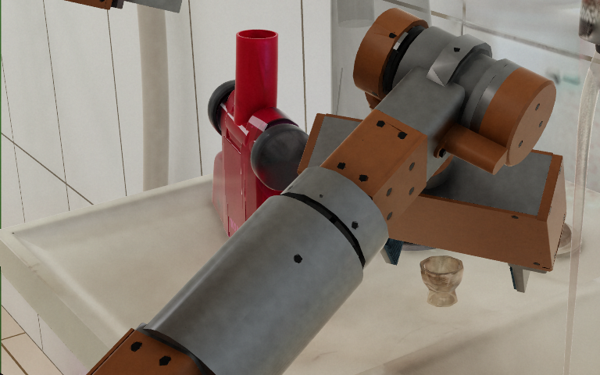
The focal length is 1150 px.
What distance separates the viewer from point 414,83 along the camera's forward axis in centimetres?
54.8

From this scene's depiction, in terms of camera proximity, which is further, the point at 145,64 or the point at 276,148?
the point at 145,64

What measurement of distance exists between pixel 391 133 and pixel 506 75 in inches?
2.50

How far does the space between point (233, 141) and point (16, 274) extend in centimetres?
23.1

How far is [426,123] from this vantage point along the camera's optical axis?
0.532 m

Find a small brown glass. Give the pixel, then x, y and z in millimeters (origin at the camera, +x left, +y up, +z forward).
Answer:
[439, 269], at (-112, -66, 924)

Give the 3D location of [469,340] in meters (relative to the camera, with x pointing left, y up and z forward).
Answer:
(-0.128, -0.115, 0.861)

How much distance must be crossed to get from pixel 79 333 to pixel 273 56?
274mm

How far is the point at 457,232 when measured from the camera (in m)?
0.729

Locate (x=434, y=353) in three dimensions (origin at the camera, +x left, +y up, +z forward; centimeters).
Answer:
(-10.0, -12.3, 84.6)

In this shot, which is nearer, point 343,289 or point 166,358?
point 166,358

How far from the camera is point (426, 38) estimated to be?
0.560m

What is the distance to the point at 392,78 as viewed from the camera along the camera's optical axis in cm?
56.9

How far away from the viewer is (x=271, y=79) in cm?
95.3

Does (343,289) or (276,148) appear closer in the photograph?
(343,289)

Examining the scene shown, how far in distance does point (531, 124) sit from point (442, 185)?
147 millimetres

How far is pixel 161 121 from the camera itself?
5.846 feet

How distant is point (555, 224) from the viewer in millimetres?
707
